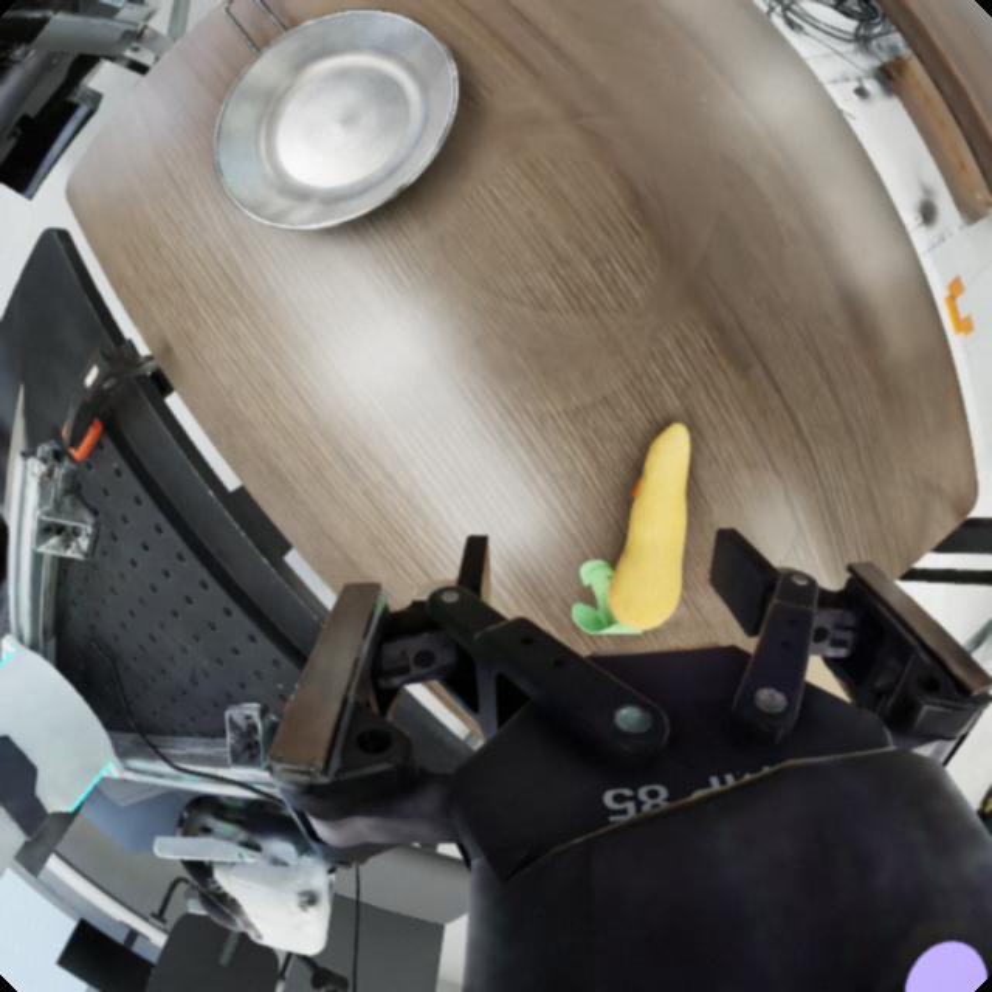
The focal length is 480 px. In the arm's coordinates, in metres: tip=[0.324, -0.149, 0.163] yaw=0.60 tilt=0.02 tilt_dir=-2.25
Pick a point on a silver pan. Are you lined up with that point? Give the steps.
Silver pan: at (316, 118)
Spot straight below the gripper: (574, 468)
Gap right in the picture ≈ -0.137 m
Gap up in the picture ≈ 0.209 m
Picture right, in the arm's axes = (cos(yaw), sin(yaw)) = (cos(0.60), sin(0.60)) = (0.825, 0.565)
Picture up, in the arm's axes = (-sin(yaw), cos(yaw)) = (-0.565, 0.825)
Move = gap right × picture right + gap up × picture up = -0.137 × (0.825, 0.565) + 0.209 × (-0.565, 0.825) = (-0.231, 0.095) m
Target = tip + move = (0.324, -0.149) + (-0.231, 0.095) = (0.093, -0.054) m
Length of the move = √((-0.231)² + 0.095²) = 0.250 m
Lined up (within 0.02 m)? 0.250 ≥ 0.02, so no
